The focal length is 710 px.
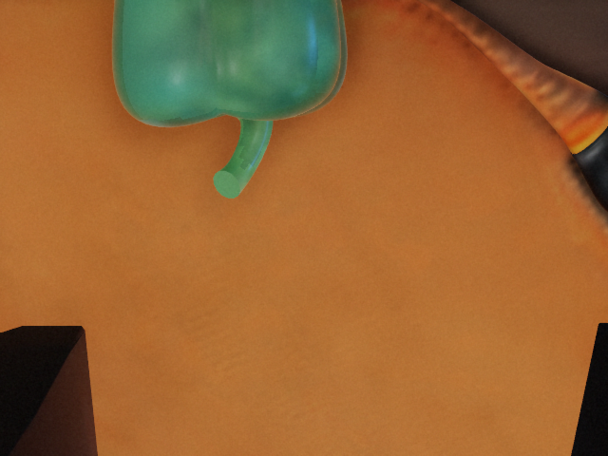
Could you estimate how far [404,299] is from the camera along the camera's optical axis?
0.193 meters

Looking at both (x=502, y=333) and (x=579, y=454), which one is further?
(x=502, y=333)

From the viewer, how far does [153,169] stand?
0.181 metres

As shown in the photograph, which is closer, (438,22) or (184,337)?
(438,22)

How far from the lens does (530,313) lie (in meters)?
0.194

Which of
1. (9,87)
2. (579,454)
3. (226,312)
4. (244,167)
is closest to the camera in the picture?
(579,454)

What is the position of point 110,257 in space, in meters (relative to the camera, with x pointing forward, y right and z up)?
(0.188, -0.051, -0.008)

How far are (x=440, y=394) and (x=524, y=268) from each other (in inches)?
1.72

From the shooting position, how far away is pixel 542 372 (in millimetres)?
200

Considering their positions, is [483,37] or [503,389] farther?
[503,389]

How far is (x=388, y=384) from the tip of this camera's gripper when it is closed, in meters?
0.126

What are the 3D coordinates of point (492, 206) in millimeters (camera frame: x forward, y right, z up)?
(184, 49, 6)

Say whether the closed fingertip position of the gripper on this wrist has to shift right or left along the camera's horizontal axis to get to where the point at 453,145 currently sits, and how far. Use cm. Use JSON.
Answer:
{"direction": "right", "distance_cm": 3.4}

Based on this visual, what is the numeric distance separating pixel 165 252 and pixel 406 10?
0.282ft

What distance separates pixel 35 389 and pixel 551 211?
0.496ft

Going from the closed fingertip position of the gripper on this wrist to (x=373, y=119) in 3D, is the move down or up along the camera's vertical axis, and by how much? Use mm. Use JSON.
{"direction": "up", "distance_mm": 45}

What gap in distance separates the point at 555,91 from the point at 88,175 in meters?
0.117

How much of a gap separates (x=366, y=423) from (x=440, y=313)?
0.040 m

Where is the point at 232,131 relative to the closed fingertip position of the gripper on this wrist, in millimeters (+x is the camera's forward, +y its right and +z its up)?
(97, -22, 42)

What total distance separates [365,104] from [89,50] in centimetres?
6.8

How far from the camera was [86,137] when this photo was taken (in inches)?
7.00

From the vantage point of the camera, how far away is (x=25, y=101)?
0.574ft

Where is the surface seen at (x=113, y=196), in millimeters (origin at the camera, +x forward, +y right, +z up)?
(183, -49, 8)

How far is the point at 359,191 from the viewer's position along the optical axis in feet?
0.600

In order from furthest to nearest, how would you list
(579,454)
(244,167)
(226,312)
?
1. (226,312)
2. (244,167)
3. (579,454)

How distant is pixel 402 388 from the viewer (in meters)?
0.202

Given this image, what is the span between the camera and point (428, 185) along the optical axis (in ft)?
0.598
